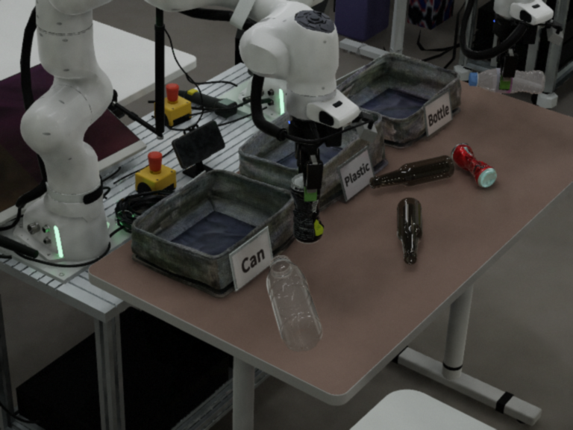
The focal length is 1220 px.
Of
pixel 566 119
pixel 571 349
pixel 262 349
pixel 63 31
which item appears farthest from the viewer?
pixel 571 349

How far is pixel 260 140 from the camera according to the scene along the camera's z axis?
8.932 ft

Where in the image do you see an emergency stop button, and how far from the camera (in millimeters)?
[174, 101], 3174 millimeters

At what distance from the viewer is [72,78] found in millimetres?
2445

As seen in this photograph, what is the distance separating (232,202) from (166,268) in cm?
27.6

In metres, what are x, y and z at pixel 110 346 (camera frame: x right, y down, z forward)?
(-0.379, 0.284, 2.639)

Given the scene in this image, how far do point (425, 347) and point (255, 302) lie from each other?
1.376 meters

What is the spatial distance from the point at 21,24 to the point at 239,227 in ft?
4.558

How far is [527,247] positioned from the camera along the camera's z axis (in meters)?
4.052

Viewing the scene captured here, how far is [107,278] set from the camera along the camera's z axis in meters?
2.367

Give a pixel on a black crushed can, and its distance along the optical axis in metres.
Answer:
[309,231], 2.300 metres

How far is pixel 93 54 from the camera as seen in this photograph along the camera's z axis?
8.041 ft

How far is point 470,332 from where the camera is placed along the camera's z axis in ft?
12.001

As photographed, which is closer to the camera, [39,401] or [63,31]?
[63,31]

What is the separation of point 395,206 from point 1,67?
1.303 meters

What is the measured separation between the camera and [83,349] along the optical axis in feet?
10.397

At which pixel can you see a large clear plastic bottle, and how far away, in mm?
[280,275], 2268 mm

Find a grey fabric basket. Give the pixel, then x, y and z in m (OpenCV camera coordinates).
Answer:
(183, 220), at (-0.212, 0.012, 2.521)

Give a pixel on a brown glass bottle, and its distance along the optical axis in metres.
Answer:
[424, 167], 2.669 metres

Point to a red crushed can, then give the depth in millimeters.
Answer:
(466,157), 2718 millimeters

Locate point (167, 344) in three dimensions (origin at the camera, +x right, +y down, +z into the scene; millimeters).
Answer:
(-311, 339, 3198)

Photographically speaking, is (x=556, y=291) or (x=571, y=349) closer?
(x=571, y=349)

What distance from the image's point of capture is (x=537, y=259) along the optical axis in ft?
13.107
